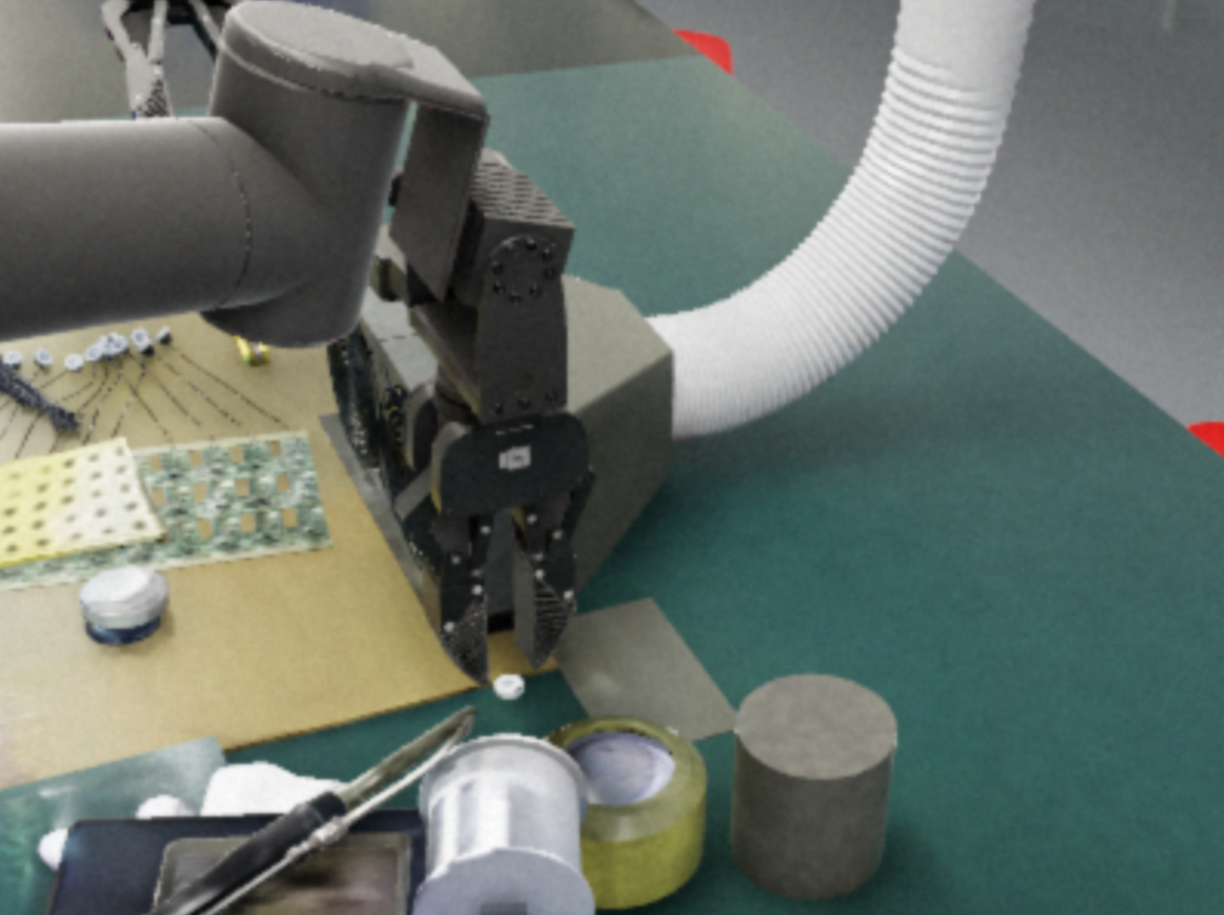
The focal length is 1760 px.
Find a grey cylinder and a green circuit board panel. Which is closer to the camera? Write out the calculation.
Grey cylinder: pixel (787, 827), depth ≈ 84.0 cm
Green circuit board panel: pixel (72, 565), depth ≈ 103.6 cm
Compare the depths: 84.0 < 103.6
Closer to the camera: grey cylinder
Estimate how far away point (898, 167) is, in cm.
112.5
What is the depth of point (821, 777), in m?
0.821
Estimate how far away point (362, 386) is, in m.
1.084
